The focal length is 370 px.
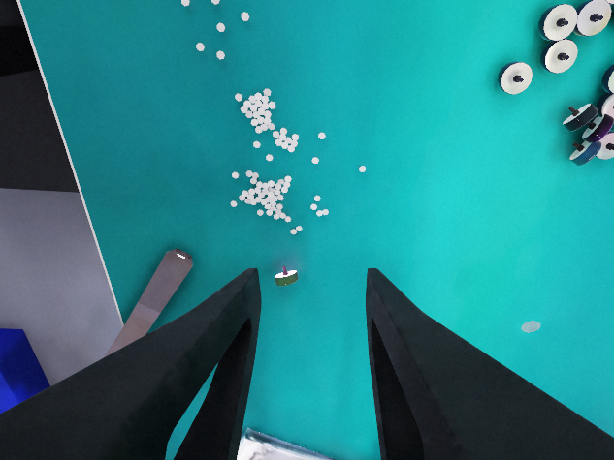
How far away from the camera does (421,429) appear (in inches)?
2.17

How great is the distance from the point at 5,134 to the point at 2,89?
8.0cm

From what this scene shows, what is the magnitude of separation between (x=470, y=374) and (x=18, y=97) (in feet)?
2.681

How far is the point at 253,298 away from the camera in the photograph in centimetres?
10.6

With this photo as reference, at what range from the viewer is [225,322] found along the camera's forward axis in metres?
0.081

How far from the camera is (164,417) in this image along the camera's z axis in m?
0.056

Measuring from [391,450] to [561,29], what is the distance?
113 millimetres

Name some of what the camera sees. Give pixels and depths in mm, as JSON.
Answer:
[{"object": "tweezers", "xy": [150, 302], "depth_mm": 149}]

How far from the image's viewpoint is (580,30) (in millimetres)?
91

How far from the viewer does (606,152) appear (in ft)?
0.352

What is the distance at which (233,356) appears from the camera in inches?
3.91

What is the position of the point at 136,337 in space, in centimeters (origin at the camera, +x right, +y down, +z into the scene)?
(-6.8, 4.3, 15.7)

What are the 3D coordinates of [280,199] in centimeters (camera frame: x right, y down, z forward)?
(-0.8, -1.0, 12.5)

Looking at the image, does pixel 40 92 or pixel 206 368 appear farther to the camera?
pixel 40 92

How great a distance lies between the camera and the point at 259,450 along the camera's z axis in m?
0.200

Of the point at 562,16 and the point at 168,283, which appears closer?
the point at 562,16

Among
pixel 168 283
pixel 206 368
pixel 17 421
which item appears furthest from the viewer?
pixel 168 283

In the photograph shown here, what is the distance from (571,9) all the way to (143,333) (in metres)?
0.178
